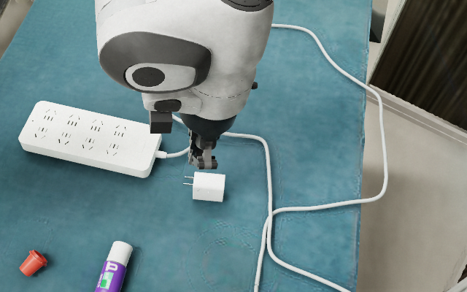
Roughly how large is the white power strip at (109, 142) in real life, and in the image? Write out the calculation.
Real size ≈ 24.9 cm
Edges: (25, 123), (166, 156)
Size in pixels = √((166 - 25)² + (156 - 123)²) = 145 px
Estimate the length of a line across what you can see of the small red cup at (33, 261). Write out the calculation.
Real size ≈ 3.9 cm
Edges: (23, 272), (41, 254)
Size in pixels = √((41 - 23)² + (272 - 254)²) = 25 px
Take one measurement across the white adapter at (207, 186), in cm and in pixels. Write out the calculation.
Real size ≈ 6.7 cm
Edges: (183, 184), (223, 188)
Size in pixels = √((223 - 183)² + (188 - 184)²) = 40 px
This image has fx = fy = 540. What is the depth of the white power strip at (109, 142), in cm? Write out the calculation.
Depth = focal length × real size / size in pixels = 540 × 24.9 / 145 = 92.7 cm
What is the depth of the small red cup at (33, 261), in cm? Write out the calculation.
Depth = focal length × real size / size in pixels = 540 × 3.9 / 25 = 84.2 cm
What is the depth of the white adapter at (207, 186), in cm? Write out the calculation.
Depth = focal length × real size / size in pixels = 540 × 6.7 / 40 = 90.5 cm
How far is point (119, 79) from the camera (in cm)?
53.8
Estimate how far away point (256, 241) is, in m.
0.872
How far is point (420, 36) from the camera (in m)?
1.599
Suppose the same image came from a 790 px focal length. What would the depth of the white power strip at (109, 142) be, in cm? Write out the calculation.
Depth = focal length × real size / size in pixels = 790 × 24.9 / 145 = 135.7 cm
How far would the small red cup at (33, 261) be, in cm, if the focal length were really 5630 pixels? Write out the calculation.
Depth = focal length × real size / size in pixels = 5630 × 3.9 / 25 = 878.3 cm
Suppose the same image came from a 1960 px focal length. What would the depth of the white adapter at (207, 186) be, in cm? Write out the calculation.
Depth = focal length × real size / size in pixels = 1960 × 6.7 / 40 = 328.3 cm
